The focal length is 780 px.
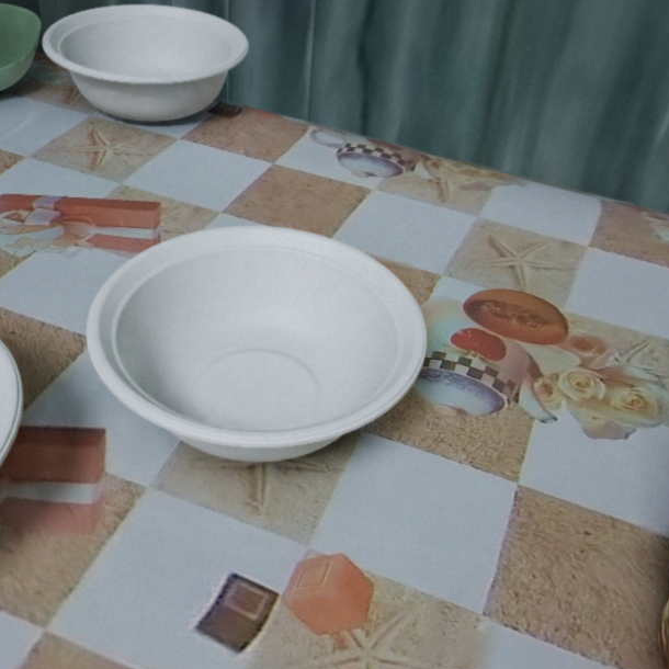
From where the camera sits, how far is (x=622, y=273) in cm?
44.9

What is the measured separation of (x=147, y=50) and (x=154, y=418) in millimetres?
410

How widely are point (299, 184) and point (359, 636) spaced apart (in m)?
0.30

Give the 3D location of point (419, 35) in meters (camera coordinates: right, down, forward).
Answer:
(0.095, -0.335, 0.880)

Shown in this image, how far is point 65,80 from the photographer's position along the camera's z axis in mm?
581

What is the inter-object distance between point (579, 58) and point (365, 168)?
16.84 inches

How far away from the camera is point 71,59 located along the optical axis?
0.55 metres

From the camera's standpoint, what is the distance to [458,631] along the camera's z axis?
0.27 metres

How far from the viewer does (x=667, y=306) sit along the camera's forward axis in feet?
1.41

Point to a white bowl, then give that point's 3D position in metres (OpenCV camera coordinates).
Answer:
(112, 42), at (-0.164, -0.216, 0.580)

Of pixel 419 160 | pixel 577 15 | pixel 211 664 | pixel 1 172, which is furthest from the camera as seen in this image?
pixel 577 15

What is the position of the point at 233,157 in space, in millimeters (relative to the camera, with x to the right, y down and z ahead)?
(-67, -116, 514)

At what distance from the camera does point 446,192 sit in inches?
19.80

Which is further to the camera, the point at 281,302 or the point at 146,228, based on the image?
the point at 146,228

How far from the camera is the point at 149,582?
27.4 cm

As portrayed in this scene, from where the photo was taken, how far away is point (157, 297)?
13.75 inches

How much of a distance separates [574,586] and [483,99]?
0.77 m

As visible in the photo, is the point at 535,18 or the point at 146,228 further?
the point at 535,18
